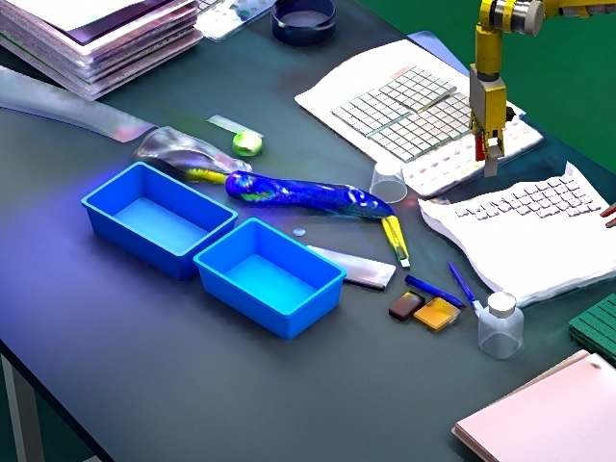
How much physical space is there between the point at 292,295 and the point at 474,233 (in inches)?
14.52

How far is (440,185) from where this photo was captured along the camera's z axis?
4299mm

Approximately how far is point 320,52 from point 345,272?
818 mm

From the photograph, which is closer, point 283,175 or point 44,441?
point 283,175

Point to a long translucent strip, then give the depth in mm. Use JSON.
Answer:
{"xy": [120, 130], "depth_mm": 4475}

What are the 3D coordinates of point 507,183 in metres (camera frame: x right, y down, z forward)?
(0.392, -0.093, 4.309)

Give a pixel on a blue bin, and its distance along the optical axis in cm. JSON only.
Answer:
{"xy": [150, 202], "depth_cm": 429.1}

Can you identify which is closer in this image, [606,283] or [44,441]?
[606,283]

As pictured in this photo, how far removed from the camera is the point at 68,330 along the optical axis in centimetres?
401.2

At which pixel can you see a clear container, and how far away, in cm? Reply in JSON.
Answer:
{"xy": [493, 328], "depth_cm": 387.6}

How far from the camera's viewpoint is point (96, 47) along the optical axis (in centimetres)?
448.3

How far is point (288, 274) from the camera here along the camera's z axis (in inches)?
161.82

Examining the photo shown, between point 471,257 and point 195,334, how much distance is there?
53.3 centimetres

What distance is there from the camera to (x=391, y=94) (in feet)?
14.836

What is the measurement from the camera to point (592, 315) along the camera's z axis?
395.6 cm

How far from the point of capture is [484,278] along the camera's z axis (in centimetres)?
405.1

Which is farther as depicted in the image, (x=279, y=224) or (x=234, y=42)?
(x=234, y=42)

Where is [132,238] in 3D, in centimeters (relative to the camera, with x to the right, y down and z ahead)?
(-33.1, 1.4, 413.4)

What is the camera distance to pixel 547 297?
4025 millimetres

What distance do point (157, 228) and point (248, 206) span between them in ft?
0.612
